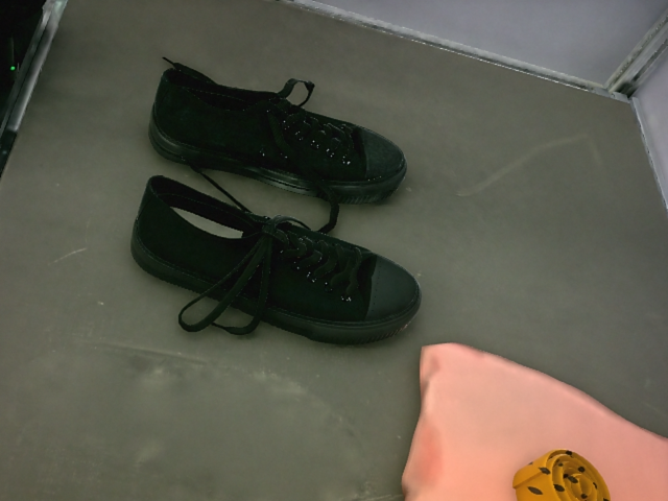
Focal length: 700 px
Prompt: how about the lace at pixel (272, 121), is it farther than 1 m from the camera
Return a boolean.
Response: False

Prompt: Checking: how far is point (621, 424) from my camera right now, in m?
Response: 0.631 m

Prompt: Give me the range from the camera to the black shoe at pixel (197, 133). Use m.
Response: 0.617 m

Prompt: How far from the camera would you say point (522, 13) is, in m?
Response: 0.932 m

